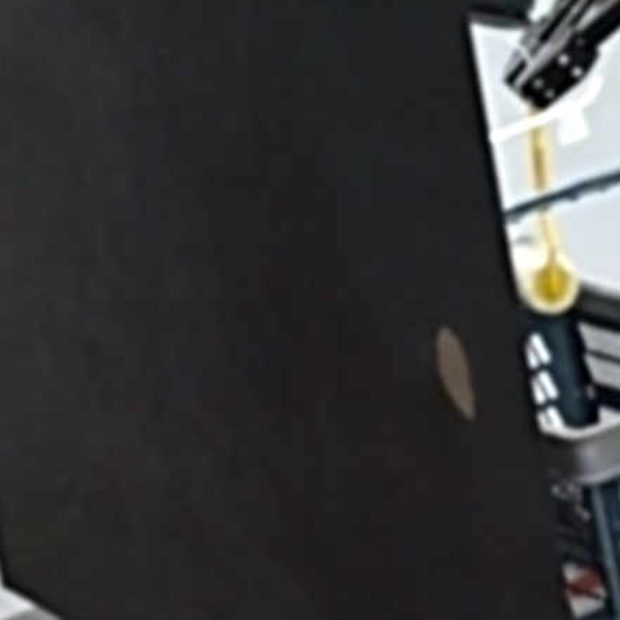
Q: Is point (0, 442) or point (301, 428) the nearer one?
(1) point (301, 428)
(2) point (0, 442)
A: (1)
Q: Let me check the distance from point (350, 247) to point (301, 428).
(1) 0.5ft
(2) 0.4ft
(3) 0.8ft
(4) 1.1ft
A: (1)
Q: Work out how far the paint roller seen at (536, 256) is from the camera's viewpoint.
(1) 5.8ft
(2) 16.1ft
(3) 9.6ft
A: (3)
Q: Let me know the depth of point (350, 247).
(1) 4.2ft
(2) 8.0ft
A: (2)
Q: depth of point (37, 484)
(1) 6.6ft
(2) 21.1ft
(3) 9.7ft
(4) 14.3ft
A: (3)
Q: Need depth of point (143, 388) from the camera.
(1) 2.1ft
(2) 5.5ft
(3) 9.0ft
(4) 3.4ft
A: (3)
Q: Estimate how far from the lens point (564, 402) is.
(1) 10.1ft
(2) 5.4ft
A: (1)
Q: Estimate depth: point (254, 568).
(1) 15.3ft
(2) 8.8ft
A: (2)
